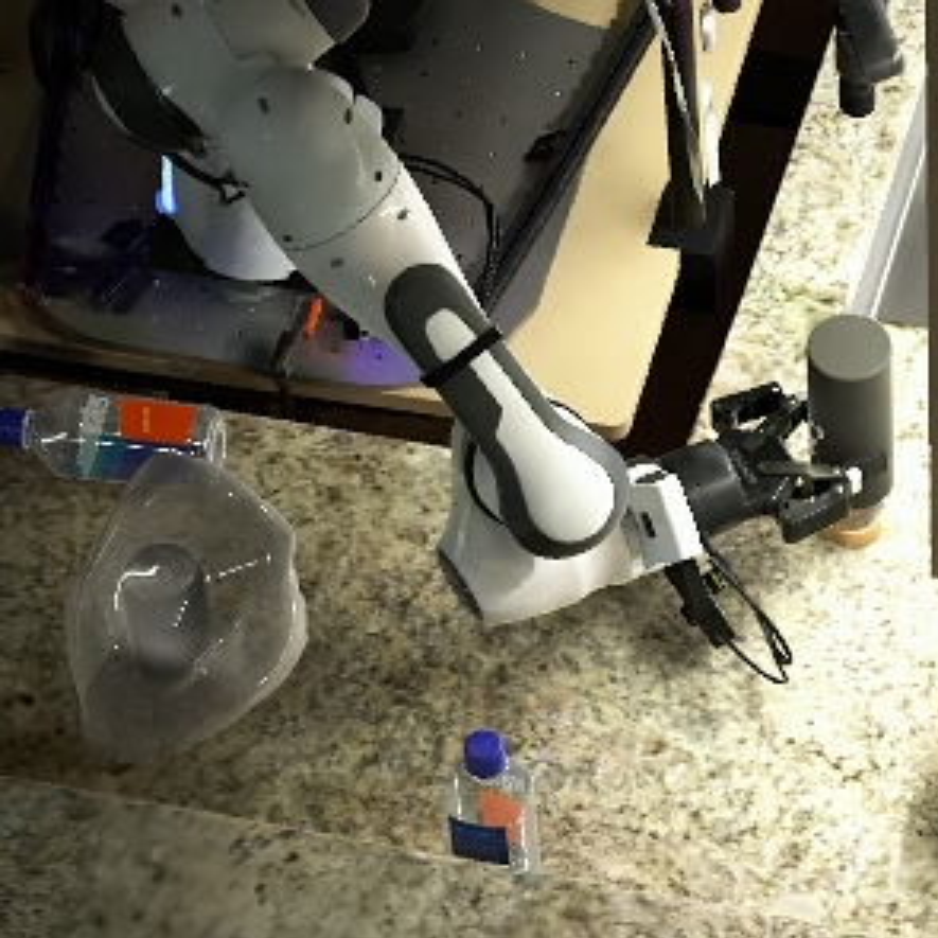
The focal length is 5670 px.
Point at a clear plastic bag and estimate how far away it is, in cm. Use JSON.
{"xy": [141, 602], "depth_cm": 432.2}
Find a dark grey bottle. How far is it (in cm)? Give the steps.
Location: (834, 383)
Opposite edges: (807, 422), (893, 422)
Size in the image = 893 - 807 = 86 px
Real size ~ 6.7 cm
Depth = focal length * real size / size in the image = 5670 * 6.7 / 86 = 441.7 cm
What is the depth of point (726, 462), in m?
4.393
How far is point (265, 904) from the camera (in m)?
4.184
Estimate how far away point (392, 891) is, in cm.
419.2
